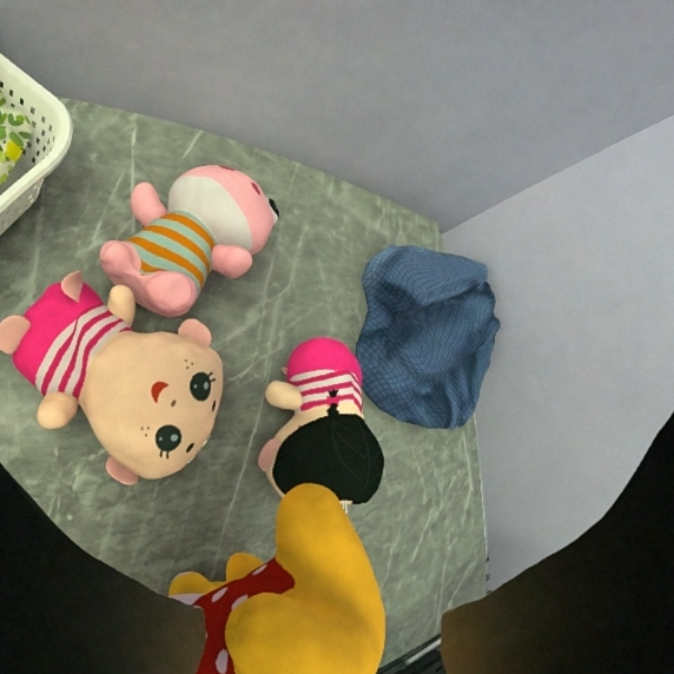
Does the end effector need a leftward or rightward shift to align with the doll stuffed toy at column 334, row 411?
A: right
B: left
A

Does the end effector need a leftward or rightward shift to align with the point at column 288, row 447?
A: right
B: left
B

Does the end effector need a leftward or rightward shift to align with the pink stuffed toy at column 166, row 256?
A: right
B: left
B

Does the end effector need a leftward or rightward shift to align with the point at column 93, row 233?
A: left
B: right
A

Does the end effector need a leftward or rightward shift to align with the point at column 195, row 530?
A: right
B: left
B

In the wrist camera, up or down from the end effector centerline, how far is the pink stuffed toy at column 166, row 256?
A: up by 15.1 cm
B: down by 15.1 cm
A

